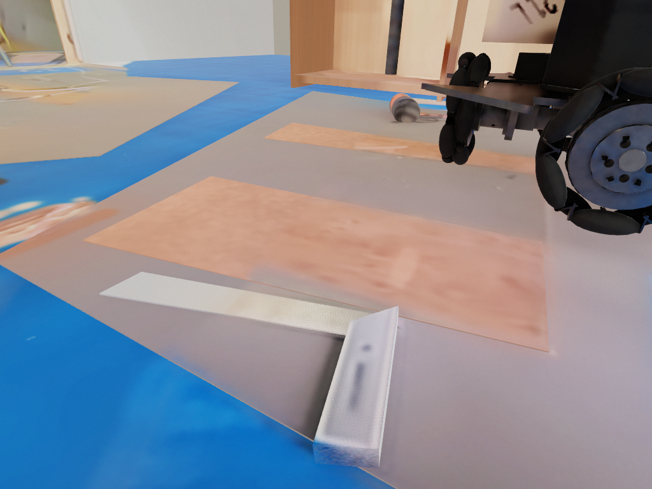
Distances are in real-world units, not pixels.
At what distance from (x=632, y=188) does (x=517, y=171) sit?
0.321m

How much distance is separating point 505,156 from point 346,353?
2.265 ft

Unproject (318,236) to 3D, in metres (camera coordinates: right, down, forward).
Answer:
(-0.009, -0.009, 0.460)

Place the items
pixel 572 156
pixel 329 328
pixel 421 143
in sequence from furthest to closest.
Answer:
pixel 421 143 > pixel 572 156 > pixel 329 328

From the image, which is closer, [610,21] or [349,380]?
[349,380]

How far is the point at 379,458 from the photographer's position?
21.2 centimetres

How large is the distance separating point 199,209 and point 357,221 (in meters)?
0.213

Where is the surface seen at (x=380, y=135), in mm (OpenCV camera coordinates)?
(132, -263, 934)

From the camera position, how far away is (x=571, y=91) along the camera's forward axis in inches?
19.30

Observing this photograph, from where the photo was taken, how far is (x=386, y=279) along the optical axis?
1.259 feet

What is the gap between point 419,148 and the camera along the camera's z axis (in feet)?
2.766

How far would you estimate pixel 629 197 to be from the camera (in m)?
0.413

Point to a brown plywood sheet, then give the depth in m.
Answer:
(486, 287), 0.376 m

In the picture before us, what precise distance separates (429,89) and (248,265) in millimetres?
355

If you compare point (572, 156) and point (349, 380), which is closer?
point (349, 380)

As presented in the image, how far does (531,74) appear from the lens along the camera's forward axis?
63.2 centimetres

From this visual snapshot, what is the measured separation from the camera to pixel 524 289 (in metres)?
0.375

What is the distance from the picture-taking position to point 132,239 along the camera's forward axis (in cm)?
44.0

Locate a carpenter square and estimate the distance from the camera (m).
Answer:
[358,379], 0.248 m
